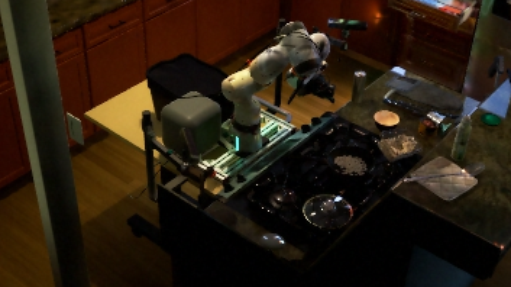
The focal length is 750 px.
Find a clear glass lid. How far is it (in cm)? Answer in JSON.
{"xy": [324, 206], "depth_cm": 286.1}
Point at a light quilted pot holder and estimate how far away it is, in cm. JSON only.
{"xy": [449, 184], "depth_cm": 288.1}
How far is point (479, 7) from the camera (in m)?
4.72
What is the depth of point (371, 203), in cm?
303.7
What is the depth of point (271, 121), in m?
3.56
